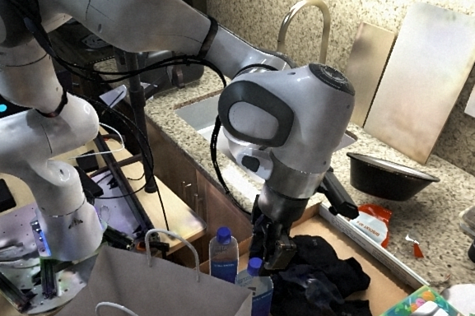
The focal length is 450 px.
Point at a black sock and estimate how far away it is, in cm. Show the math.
Position in the image: (351, 276)
Edges: (299, 238), (365, 290)
Size in pixels = sqrt((365 - 299)**2 + (290 - 238)**2) = 84 px
True size ~ 18.3 cm
Distance from the camera = focal length * true size / size in pixels = 450 * 18.3 / 84 = 98.0 cm
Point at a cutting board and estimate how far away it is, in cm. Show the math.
Position in the image: (428, 73)
Edges: (398, 151), (451, 10)
Size in pixels = sqrt((451 - 398)**2 + (151 - 10)**2) = 151 px
True size ~ 40.9 cm
Distance from the camera = focal length * true size / size in pixels = 450 * 40.9 / 151 = 121.9 cm
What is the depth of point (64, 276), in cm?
114.2
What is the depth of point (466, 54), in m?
1.139
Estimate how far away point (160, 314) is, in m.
0.741
